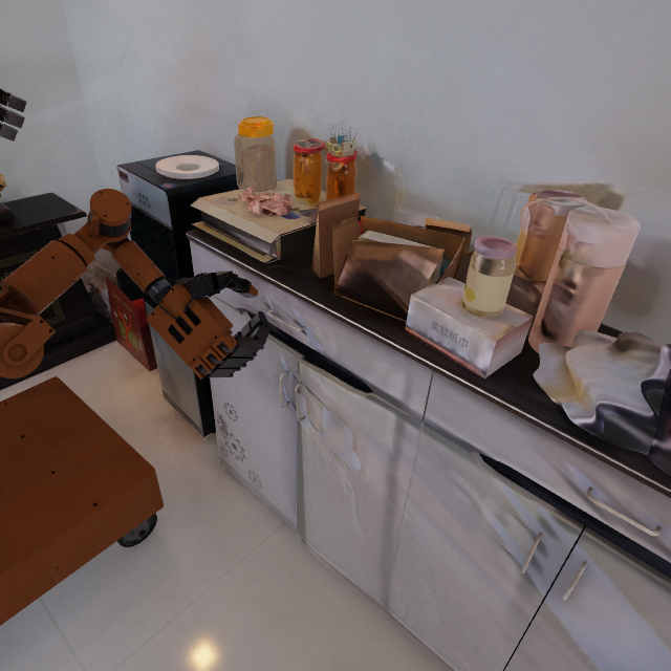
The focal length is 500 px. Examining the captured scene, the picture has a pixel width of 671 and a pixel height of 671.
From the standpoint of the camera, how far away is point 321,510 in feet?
4.468

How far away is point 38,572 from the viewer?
1192 millimetres

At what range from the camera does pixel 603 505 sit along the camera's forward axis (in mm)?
736

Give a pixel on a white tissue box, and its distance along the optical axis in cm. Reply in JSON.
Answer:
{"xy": [441, 300], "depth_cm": 87.8}

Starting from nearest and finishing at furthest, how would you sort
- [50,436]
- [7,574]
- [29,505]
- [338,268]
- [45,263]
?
1. [45,263]
2. [338,268]
3. [7,574]
4. [29,505]
5. [50,436]

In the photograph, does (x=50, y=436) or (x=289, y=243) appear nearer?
(x=289, y=243)

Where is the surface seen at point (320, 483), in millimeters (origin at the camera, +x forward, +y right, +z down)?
(1306, -40, 386)

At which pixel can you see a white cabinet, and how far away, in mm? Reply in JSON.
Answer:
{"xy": [303, 321], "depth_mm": 1084}

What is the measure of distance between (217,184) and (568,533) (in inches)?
47.30

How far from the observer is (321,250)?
1.060 meters

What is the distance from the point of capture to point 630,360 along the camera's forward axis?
0.743 metres

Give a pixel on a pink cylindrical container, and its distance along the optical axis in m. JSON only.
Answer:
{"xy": [597, 274], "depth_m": 0.775}

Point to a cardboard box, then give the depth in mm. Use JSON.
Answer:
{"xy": [391, 273], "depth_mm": 951}

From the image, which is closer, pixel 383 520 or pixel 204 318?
pixel 204 318

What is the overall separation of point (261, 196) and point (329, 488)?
29.32 inches

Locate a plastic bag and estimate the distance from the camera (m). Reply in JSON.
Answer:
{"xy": [592, 381], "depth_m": 0.741}

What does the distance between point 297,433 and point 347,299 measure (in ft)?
1.393

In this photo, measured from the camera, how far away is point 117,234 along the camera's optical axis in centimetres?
89.4

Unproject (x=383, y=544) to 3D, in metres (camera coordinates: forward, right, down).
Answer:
(1.236, 0.117, 0.515)

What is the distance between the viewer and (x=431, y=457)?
0.984 metres

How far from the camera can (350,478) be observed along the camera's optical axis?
1203 mm

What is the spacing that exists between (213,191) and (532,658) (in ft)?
4.484
